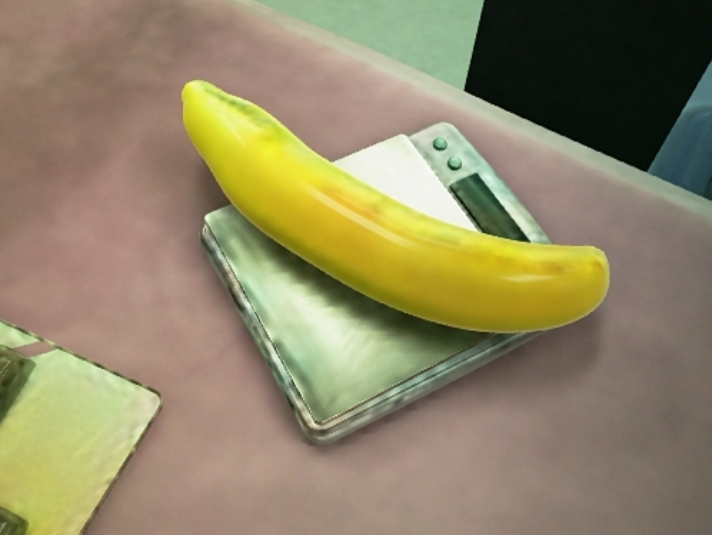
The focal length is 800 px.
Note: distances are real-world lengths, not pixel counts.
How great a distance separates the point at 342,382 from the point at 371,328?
2.4cm

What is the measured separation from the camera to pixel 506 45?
52.6cm

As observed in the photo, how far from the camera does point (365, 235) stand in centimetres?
27.9

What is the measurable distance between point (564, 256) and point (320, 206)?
8.8cm

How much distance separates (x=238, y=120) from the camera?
304 millimetres

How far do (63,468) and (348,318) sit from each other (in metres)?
0.11

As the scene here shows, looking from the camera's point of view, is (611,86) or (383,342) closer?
(383,342)

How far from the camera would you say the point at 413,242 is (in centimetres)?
27.6

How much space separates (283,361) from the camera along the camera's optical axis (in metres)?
0.29

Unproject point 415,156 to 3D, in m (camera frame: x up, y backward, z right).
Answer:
(0.047, -0.341, 0.025)

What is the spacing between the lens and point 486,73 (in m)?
0.55

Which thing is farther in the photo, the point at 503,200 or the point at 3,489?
the point at 503,200

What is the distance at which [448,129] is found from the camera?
0.36 metres

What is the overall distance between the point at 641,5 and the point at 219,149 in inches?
11.06

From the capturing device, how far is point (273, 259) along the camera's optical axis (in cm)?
31.2

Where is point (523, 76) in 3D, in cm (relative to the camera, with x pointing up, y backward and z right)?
(12.9, -53.9, 11.3)

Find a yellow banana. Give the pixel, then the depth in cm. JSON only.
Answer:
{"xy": [302, 218], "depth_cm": 28.6}

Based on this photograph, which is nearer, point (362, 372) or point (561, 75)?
point (362, 372)
